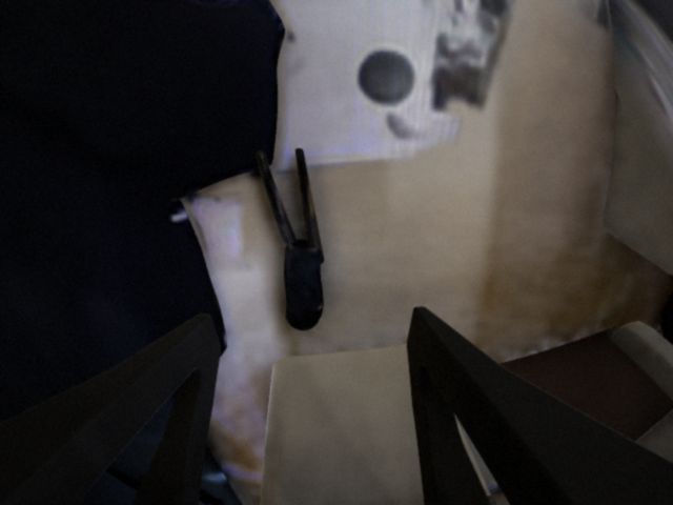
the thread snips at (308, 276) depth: 12.6 centimeters
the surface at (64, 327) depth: 10.7 centimeters
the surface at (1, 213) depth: 8.8 centimeters
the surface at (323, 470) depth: 9.5 centimeters
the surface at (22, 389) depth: 10.9 centimeters
